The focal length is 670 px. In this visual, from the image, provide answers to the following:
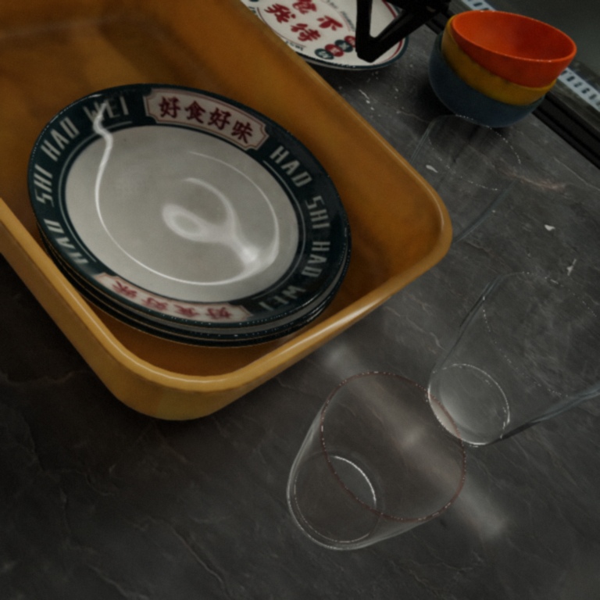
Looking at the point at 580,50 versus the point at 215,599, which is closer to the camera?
the point at 215,599

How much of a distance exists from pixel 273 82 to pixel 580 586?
0.388 m

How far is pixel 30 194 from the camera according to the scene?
36.6cm

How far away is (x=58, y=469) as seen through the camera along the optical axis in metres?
0.327

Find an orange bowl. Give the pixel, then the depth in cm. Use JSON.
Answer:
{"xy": [519, 41], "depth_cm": 64.3}

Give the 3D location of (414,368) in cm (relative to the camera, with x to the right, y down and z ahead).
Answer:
(7.6, 4.5, 43.9)

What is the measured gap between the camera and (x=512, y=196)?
592 mm

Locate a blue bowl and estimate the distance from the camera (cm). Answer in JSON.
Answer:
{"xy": [461, 93], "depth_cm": 59.6}

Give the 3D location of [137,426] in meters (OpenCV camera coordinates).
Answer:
(-0.086, 0.067, 0.353)

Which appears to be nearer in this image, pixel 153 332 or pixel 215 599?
pixel 215 599

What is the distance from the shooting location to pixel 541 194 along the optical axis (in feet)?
1.997

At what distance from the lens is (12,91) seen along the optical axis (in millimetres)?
463

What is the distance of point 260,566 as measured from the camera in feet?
1.089

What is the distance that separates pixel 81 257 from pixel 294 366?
140 mm

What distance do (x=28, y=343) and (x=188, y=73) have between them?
275 millimetres

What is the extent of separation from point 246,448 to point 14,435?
11.9 centimetres

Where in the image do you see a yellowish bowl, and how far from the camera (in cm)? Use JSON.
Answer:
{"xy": [489, 84], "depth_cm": 57.8}

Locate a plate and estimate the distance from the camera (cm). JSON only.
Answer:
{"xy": [271, 223], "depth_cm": 44.5}

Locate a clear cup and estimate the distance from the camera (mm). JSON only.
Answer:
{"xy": [363, 438], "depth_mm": 370}

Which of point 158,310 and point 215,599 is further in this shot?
point 158,310

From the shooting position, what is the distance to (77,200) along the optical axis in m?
0.395

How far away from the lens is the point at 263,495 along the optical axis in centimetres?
35.4
